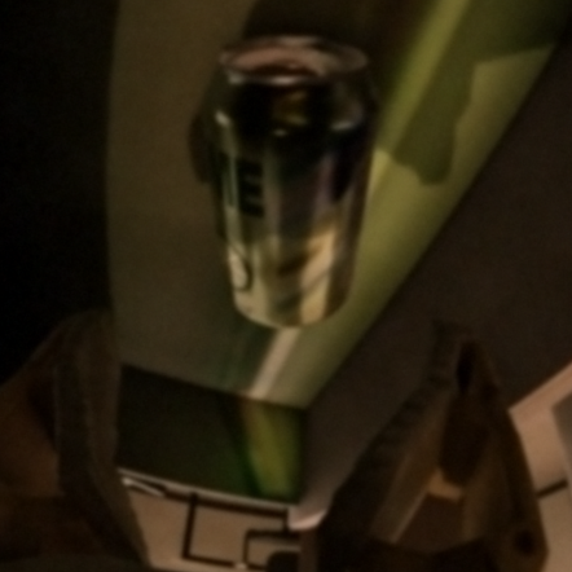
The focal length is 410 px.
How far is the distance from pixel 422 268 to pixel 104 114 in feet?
0.639

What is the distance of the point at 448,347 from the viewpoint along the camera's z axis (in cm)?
9.1

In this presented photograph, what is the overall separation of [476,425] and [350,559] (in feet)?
0.132

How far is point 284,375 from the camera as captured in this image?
0.352m

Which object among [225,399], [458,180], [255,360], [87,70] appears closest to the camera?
[87,70]

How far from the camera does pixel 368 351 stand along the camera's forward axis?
0.923 ft

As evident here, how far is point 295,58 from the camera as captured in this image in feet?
0.420

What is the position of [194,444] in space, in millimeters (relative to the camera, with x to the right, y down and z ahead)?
(-83, 142, 344)

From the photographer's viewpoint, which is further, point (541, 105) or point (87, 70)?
point (87, 70)

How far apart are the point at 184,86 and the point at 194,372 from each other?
261mm

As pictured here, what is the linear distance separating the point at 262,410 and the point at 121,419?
0.134 metres

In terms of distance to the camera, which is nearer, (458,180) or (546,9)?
(546,9)

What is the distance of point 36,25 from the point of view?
0.471 ft

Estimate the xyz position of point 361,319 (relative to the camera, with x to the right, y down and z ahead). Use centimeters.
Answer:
(5.3, 2.3, 28.3)

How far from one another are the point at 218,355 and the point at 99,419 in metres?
0.235

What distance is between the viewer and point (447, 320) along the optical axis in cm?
11.2

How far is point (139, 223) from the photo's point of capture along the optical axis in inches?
9.22

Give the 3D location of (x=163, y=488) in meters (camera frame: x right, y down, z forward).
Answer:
(-0.245, 0.403, 0.725)

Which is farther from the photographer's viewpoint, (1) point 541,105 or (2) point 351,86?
(1) point 541,105

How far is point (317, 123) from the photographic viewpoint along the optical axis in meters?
0.114

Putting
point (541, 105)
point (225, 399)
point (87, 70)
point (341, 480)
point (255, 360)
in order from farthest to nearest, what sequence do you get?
point (225, 399), point (255, 360), point (341, 480), point (87, 70), point (541, 105)

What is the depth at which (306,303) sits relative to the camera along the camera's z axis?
0.174 meters

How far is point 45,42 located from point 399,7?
16.5 cm
